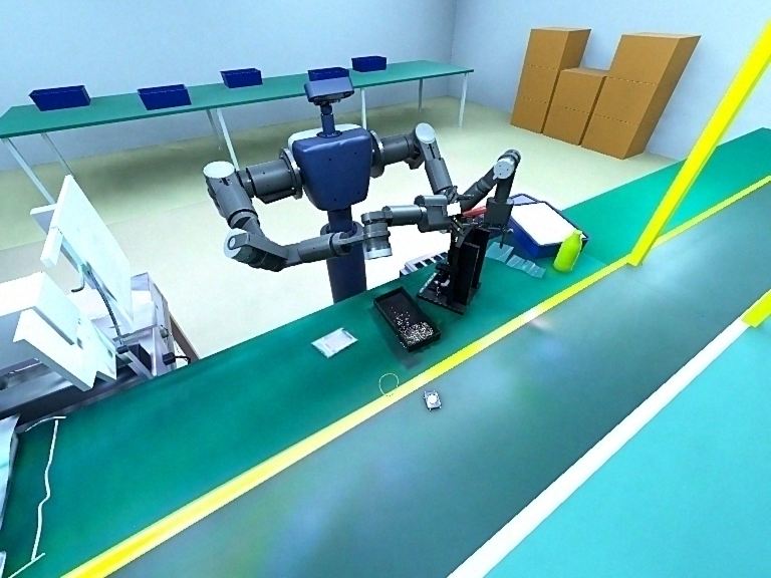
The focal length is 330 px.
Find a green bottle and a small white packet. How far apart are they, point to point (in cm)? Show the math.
Green bottle: at (574, 242), depth ≈ 115.8 cm
Small white packet: at (324, 344), depth ≈ 98.8 cm
Difference across the image ≈ 92.1 cm
Depth difference = 115.8 - 98.8 = 17.0 cm
Straight-line distance = √(difference across the image² + depth difference²) = √(92.1² + 17.0²) = 93.7 cm
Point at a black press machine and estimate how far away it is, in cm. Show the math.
Pixel: (470, 264)
Edge pixels: (439, 306), (484, 228)
Span in the image = √((484 - 439)² + (306 - 228)²) = 90 px
Actual span ≈ 28.9 cm
Depth = focal length × actual span / span in the image = 330 × 28.9 / 90 = 106.0 cm
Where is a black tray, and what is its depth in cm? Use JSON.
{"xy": [399, 296], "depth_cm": 114.8}
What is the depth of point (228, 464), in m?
0.745
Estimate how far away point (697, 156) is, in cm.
99.0
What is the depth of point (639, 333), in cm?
101.1
